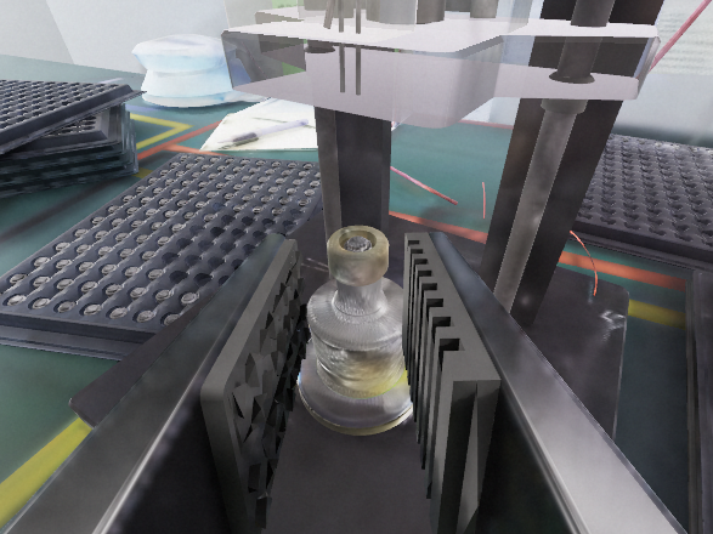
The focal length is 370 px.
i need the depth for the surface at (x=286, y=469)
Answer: approx. 14.6 cm
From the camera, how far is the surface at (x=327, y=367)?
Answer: approx. 14.7 cm
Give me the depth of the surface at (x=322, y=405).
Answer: approx. 15.2 cm
